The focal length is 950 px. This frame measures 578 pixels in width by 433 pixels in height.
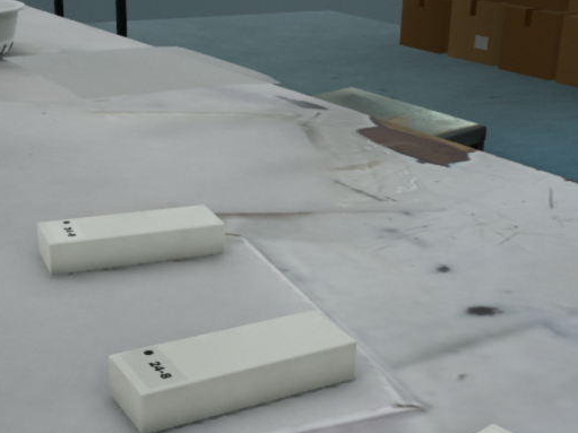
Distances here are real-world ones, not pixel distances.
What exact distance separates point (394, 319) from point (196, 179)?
0.248m

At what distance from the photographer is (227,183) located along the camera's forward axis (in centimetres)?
65.3

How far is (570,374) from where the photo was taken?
0.406 metres

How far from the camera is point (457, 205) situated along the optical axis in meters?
0.624

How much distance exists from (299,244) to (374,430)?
7.84 inches

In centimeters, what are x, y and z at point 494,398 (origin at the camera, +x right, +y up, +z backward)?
(8.5, -7.5, -38.5)

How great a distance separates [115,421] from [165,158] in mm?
368

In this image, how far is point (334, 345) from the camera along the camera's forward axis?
38.6 centimetres

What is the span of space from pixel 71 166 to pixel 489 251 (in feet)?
1.009

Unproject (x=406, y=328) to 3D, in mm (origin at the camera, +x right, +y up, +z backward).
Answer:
(56, -53, -445)

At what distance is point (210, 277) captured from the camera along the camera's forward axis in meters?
0.496

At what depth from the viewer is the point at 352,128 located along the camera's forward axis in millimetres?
813

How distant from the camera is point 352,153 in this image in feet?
2.420

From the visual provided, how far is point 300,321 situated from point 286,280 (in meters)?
0.090

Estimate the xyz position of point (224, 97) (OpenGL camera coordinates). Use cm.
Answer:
(-6.2, 11.3, -91.2)

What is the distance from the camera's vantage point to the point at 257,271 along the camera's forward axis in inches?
19.89

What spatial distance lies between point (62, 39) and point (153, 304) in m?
0.822

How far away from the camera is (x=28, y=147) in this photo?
0.724 meters
